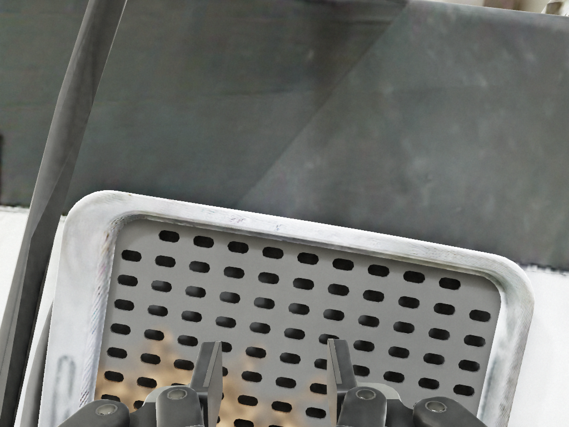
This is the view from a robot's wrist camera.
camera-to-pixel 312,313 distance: 284mm
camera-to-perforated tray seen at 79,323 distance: 283mm
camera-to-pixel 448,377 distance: 284mm
